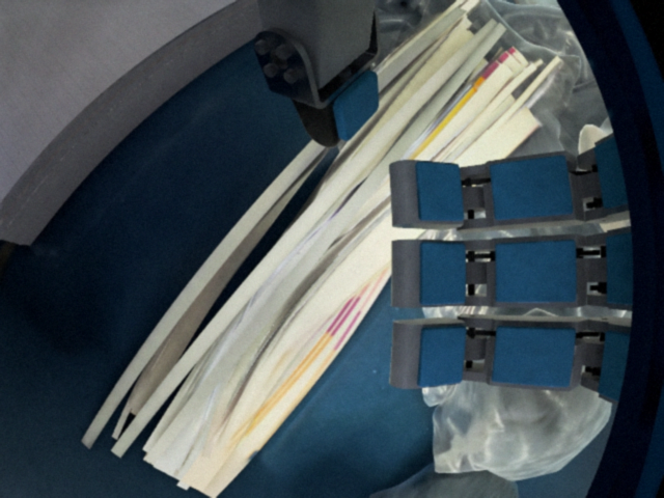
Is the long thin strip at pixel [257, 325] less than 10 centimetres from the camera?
nope
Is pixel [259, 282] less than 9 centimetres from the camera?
nope
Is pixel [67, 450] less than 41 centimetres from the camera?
yep
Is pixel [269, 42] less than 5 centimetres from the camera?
nope
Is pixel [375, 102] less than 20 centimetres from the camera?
yep
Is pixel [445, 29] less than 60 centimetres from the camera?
yep
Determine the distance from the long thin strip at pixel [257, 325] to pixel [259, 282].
around 3.1 centimetres
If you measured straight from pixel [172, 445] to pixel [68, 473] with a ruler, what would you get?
around 13.2 centimetres
